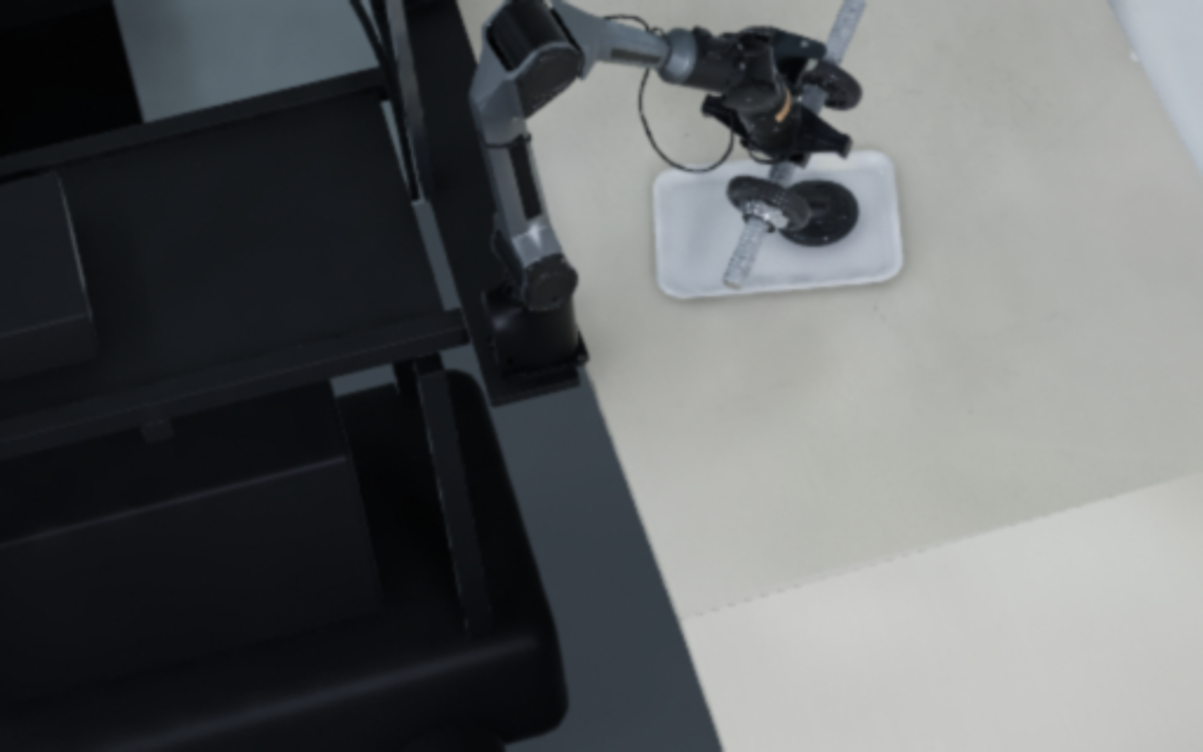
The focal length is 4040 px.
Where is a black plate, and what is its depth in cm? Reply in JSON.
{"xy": [753, 184], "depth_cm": 426.4}
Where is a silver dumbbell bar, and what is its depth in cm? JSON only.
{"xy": [755, 233], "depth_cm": 427.9}
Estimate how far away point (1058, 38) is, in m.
4.562
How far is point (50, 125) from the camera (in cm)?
520.6
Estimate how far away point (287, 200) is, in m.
4.491
